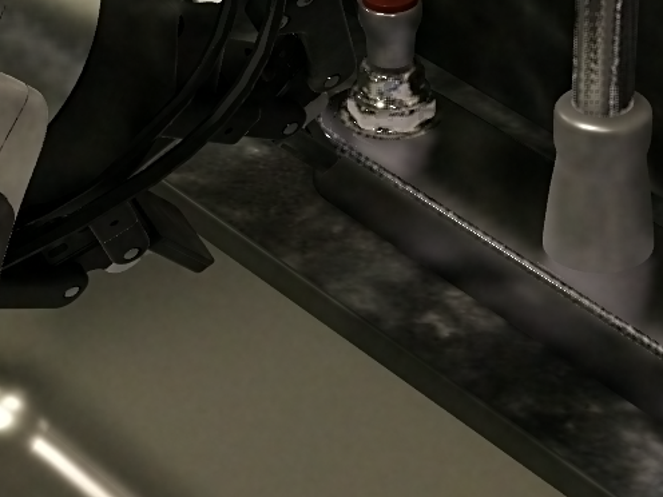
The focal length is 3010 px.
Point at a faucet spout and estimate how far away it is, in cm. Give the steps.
Location: (603, 98)
Endpoints: (574, 11), (637, 15)
Apparent size = √((637 - 574)² + (15 - 11)²) = 63 px
Physical size ≈ 1.8 cm
Depth = focal length · physical size / apparent size = 3010 · 1.8 / 63 = 86.0 cm
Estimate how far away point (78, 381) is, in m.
1.100
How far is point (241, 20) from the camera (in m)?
1.088
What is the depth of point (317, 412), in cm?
96.4
